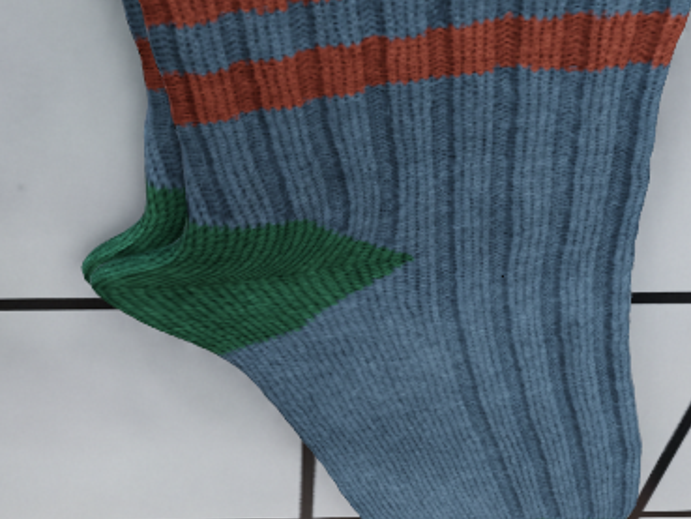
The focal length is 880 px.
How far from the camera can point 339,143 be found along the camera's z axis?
0.147 metres

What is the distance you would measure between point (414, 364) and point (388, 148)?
6.1 centimetres

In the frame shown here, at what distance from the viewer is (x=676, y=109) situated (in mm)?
160

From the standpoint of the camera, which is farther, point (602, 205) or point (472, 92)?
point (602, 205)

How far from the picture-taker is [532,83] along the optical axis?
0.141 metres

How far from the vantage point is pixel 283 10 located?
0.421 feet

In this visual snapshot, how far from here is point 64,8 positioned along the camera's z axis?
0.137m

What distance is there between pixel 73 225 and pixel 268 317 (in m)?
0.043

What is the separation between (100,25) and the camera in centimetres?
14.0

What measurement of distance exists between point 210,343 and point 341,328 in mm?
28

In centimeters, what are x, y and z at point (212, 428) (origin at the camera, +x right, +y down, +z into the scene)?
(-3.4, 4.3, 22.6)

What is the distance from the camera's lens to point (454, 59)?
0.448ft

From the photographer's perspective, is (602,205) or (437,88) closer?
(437,88)

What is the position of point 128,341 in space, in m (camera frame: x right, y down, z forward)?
(-0.050, 0.019, 0.199)

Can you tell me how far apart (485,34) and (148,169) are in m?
0.064

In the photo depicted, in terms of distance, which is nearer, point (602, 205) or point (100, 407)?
point (602, 205)

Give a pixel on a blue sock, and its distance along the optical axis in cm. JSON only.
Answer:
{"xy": [382, 44], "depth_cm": 13.4}

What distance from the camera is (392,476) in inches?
8.96
